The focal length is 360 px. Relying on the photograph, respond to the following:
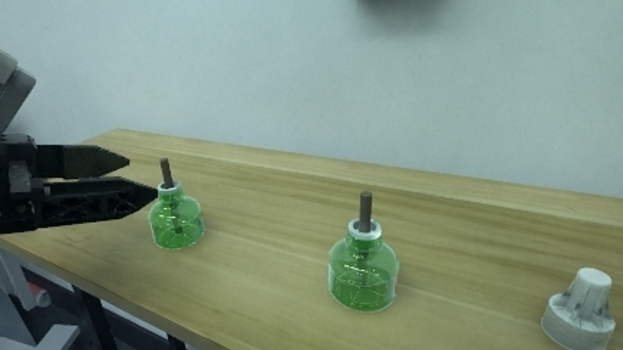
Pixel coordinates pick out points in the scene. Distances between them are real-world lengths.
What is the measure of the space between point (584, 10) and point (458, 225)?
8.00 inches

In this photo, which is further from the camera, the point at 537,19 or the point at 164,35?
the point at 164,35

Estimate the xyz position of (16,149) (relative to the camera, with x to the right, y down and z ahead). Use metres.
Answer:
(-0.186, -0.016, 0.199)

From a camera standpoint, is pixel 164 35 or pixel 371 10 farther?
pixel 164 35

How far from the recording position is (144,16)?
0.488 meters

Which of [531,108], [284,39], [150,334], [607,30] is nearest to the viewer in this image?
[607,30]

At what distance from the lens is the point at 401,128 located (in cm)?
42.6

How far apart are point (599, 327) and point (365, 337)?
0.118 meters

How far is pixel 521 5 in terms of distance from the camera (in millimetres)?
340

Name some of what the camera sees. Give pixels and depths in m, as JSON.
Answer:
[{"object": "green liquid bottle", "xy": [181, 223], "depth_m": 0.284}]

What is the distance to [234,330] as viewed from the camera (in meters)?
0.222

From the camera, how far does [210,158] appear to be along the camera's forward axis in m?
0.473

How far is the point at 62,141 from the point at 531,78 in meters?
0.817

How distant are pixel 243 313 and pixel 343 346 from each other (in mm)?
67

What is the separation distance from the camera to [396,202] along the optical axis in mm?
364

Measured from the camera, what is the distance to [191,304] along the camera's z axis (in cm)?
23.9

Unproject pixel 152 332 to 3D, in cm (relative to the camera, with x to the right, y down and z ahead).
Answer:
(-42.2, 41.3, 89.1)

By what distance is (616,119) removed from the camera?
0.355 meters
